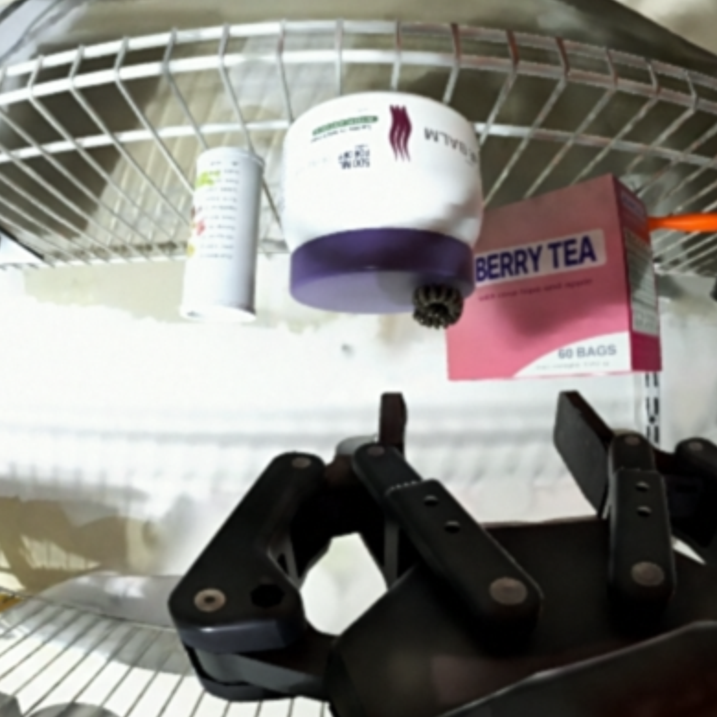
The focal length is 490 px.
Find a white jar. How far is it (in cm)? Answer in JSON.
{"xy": [346, 168], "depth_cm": 19.3}
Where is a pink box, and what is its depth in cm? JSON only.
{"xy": [589, 273], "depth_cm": 28.0}
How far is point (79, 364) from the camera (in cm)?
46.1
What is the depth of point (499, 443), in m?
0.49
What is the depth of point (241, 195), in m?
0.24
